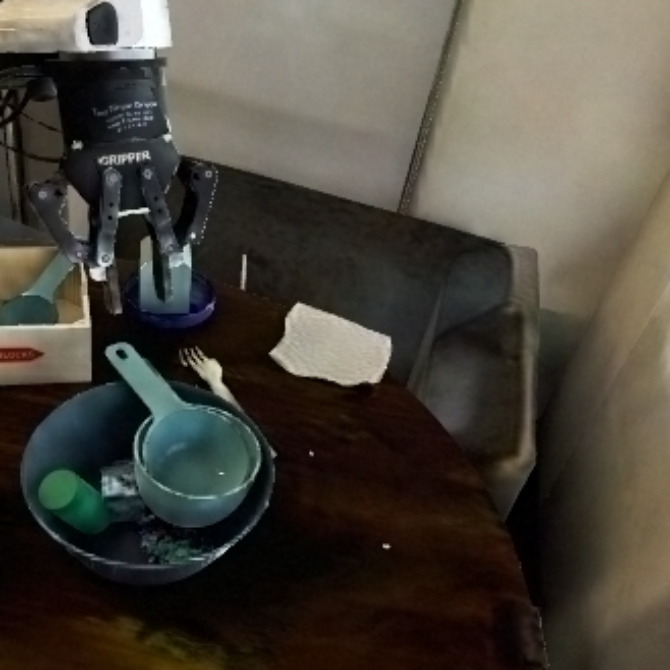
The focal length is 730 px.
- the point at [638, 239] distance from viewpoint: 179 cm
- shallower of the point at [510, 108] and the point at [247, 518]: the point at [247, 518]
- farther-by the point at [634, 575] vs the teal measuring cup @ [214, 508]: 76 cm
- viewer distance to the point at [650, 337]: 151 cm
